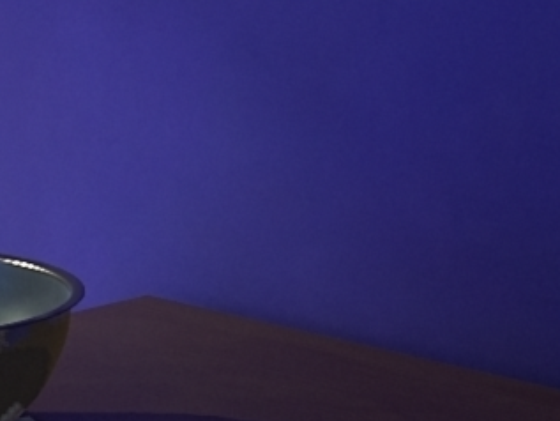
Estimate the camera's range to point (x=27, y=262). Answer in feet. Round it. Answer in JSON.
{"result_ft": 8}
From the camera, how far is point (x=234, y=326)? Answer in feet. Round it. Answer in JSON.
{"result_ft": 9}
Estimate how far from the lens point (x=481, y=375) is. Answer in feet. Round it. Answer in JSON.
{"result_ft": 8}
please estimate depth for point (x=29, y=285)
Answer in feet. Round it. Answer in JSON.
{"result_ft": 8}
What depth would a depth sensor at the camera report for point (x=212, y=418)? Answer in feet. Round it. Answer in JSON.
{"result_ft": 8}
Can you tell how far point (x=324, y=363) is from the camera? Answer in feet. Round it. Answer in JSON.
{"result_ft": 8}
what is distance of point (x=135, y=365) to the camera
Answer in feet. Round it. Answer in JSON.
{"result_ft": 8}
